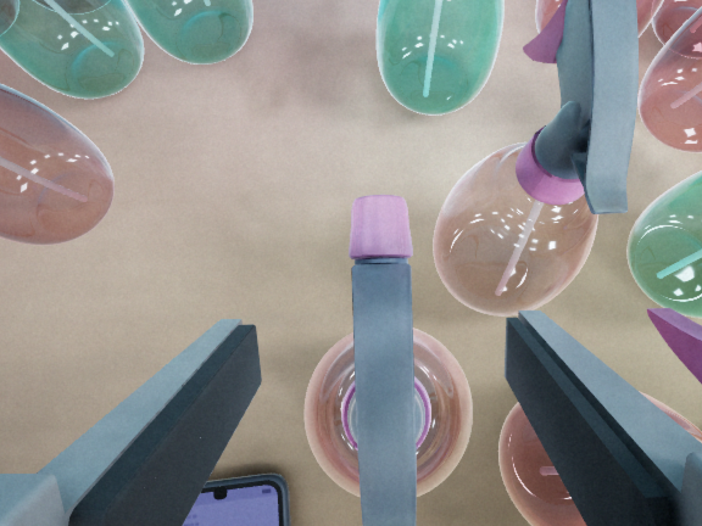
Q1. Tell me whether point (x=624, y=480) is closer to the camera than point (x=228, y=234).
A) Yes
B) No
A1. A

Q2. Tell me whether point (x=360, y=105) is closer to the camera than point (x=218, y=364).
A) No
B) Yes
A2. A

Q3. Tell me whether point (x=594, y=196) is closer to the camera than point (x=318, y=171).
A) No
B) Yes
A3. B

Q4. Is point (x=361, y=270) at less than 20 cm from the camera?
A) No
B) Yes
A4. B

